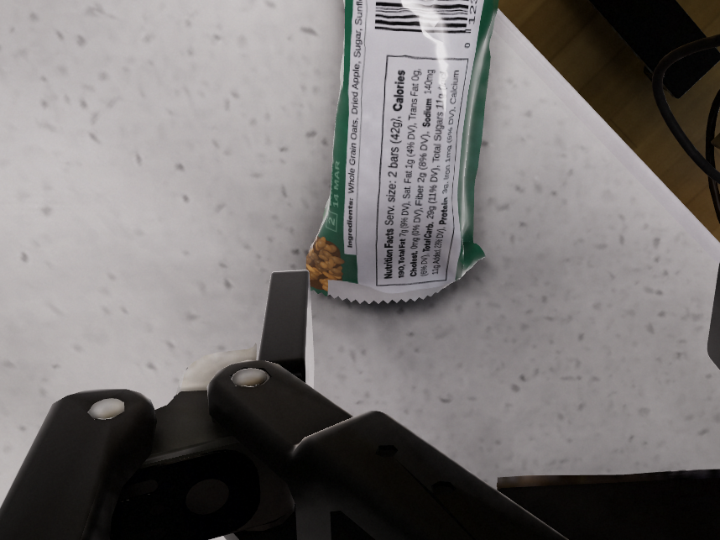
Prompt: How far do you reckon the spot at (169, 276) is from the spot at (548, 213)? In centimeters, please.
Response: 11.7 cm

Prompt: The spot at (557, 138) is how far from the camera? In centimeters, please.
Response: 25.8 cm

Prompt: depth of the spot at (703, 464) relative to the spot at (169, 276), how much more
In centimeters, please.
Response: 4.1 cm

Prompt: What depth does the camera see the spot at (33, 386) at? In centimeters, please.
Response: 27.7 cm

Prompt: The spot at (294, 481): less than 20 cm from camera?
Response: yes

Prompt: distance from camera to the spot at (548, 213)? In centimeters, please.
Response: 26.7 cm

